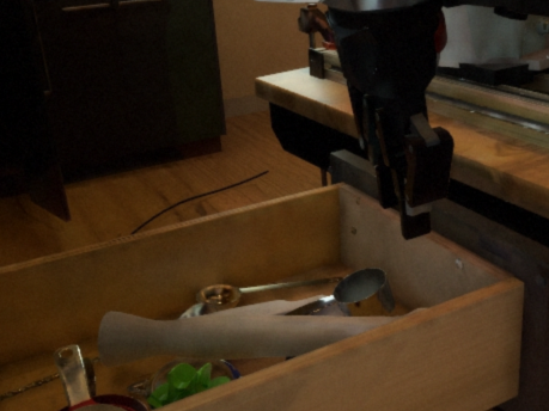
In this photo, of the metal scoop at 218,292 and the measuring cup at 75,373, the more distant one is the metal scoop.
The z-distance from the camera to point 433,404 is 512 mm.
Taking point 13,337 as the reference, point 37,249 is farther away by 1691 mm.
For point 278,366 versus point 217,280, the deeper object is point 217,280.
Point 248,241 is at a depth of 700 mm.
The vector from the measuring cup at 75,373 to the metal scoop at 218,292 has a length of 203 mm.
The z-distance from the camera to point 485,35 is 713 mm.
